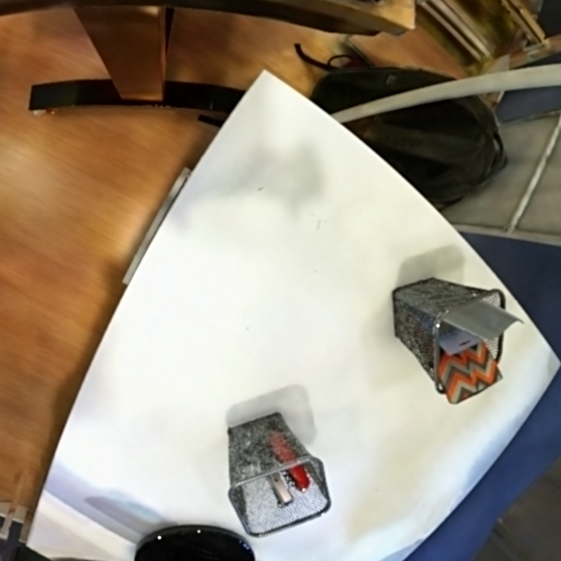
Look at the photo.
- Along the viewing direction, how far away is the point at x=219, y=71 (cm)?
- 95.9 centimeters.
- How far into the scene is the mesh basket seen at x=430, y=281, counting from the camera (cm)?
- 41.5 centimeters.
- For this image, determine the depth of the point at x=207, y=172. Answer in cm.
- 33.4 centimeters.
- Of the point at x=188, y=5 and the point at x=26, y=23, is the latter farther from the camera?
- Yes.
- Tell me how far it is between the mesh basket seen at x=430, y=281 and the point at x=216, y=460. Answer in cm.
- 34.2 centimeters.
